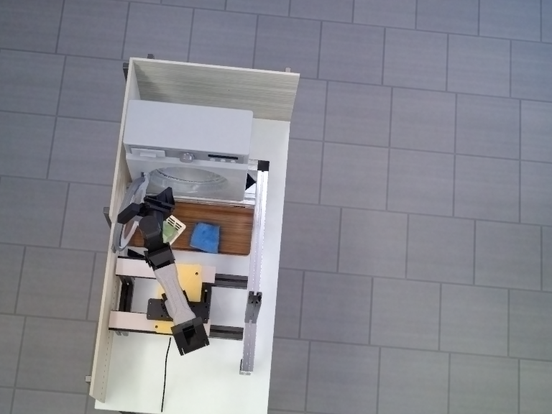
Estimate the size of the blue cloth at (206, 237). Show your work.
Real span ≈ 9.5 cm
Endpoints: (191, 234), (219, 240)
Apparent span = √((219 − 191)² + (240 − 234)²) = 29 px
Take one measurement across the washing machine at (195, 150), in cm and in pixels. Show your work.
Real span ≈ 37.9 cm
Endpoints: (123, 144), (249, 156)
Apparent span = √((249 − 123)² + (156 − 144)²) = 127 px
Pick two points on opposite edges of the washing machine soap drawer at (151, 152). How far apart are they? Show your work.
Real span ≈ 10.2 cm
Endpoints: (131, 151), (165, 154)
Apparent span = √((165 − 131)² + (154 − 151)²) = 34 px
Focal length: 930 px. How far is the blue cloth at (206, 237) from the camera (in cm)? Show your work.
Distance = focal length × real span / apparent span = 930 × 9.5 / 29 = 304.7 cm
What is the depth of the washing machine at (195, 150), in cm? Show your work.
Distance = focal length × real span / apparent span = 930 × 37.9 / 127 = 277.5 cm
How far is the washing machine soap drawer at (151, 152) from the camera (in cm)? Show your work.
Distance = focal length × real span / apparent span = 930 × 10.2 / 34 = 279.0 cm
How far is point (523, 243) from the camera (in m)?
4.20
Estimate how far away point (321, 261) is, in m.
4.12
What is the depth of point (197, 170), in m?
3.17
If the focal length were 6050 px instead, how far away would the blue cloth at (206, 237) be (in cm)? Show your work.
Distance = focal length × real span / apparent span = 6050 × 9.5 / 29 = 1981.9 cm
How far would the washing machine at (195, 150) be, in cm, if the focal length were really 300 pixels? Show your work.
Distance = focal length × real span / apparent span = 300 × 37.9 / 127 = 89.5 cm
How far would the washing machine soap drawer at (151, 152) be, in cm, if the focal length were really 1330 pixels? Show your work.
Distance = focal length × real span / apparent span = 1330 × 10.2 / 34 = 399.0 cm
